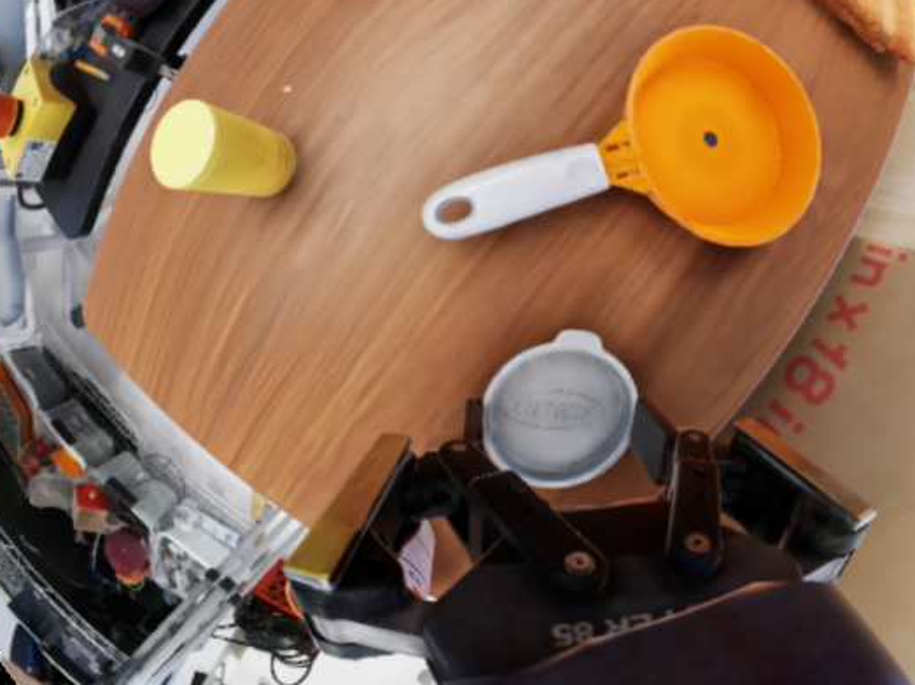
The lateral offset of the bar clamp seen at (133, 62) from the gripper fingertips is 24.1 centimeters left.
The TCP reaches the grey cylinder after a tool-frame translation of 25.7 centimeters left, 25.3 centimeters up and 3.8 centimeters forward.
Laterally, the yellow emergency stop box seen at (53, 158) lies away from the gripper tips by 36.5 centimeters left.
